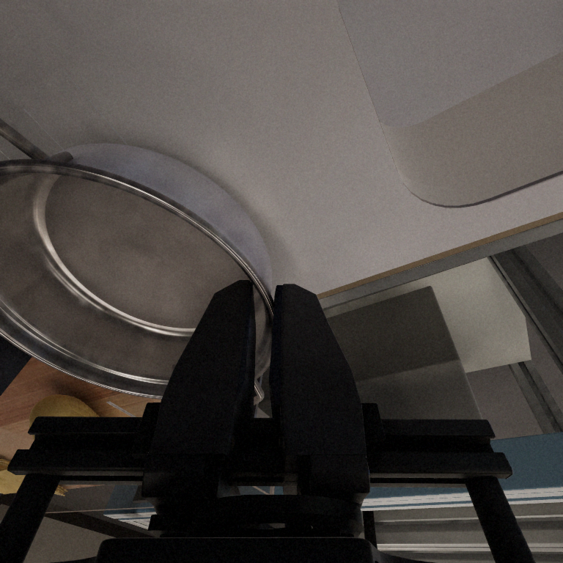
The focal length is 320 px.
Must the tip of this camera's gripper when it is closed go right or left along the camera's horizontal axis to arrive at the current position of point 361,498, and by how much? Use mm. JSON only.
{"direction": "right", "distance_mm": 19}

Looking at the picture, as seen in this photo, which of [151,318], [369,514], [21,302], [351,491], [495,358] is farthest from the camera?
[495,358]

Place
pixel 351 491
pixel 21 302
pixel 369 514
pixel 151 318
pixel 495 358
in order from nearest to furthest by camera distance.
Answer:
pixel 351 491 → pixel 21 302 → pixel 151 318 → pixel 369 514 → pixel 495 358

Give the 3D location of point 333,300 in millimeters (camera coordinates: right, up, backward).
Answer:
(46, -17, -280)

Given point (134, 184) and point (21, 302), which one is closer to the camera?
point (134, 184)

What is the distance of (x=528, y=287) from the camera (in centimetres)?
39.4

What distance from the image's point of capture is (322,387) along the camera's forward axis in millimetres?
66

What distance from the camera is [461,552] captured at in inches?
21.07

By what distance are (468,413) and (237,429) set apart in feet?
1.95

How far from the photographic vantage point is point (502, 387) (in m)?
1.07

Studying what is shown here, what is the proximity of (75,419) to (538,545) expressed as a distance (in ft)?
1.73

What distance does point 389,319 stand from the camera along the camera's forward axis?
1.800ft

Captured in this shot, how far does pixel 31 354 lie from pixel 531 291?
0.48 meters

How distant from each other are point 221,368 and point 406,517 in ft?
1.70

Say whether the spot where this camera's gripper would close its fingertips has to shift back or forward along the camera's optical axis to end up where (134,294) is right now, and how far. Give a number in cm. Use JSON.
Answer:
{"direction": "forward", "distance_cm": 3.5}

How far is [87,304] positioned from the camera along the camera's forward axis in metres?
0.14

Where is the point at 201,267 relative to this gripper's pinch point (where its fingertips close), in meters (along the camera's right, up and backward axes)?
(-0.026, 0.016, -0.021)

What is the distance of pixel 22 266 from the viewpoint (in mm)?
113

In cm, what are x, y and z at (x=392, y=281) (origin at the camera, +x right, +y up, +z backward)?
(9.1, 0.0, -25.9)

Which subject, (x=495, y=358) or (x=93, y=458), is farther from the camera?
(x=495, y=358)

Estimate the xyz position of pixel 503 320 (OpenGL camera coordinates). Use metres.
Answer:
(0.420, -0.074, -0.598)

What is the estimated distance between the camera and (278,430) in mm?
68

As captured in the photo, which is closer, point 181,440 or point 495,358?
point 181,440

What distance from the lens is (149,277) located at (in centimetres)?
12.8

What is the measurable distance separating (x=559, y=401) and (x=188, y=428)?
1.48 m

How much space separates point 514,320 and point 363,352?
312 mm

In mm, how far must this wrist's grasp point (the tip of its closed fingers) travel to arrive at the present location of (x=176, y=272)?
47
